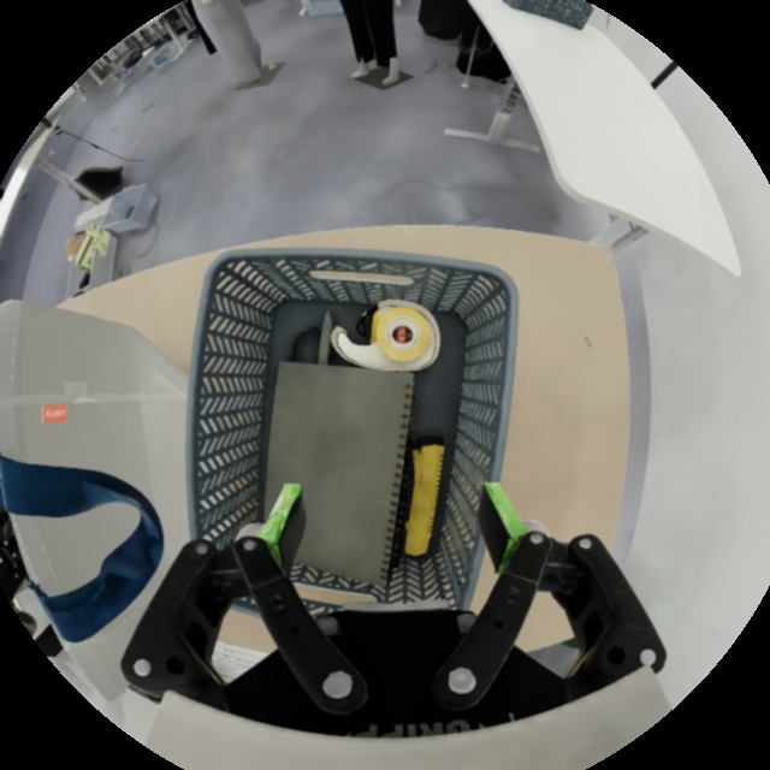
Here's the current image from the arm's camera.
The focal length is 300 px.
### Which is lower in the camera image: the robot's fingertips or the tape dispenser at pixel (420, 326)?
the robot's fingertips

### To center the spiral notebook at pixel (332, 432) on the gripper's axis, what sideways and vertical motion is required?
left: 52 millimeters, down: 29 millimeters

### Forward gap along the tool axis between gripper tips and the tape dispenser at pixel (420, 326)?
around 149 millimeters

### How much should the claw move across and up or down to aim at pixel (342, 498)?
left: 43 millimeters, down: 86 millimeters

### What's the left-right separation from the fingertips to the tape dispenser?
right: 28 millimeters

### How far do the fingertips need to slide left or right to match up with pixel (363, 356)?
left: 24 millimeters

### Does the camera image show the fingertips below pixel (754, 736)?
no

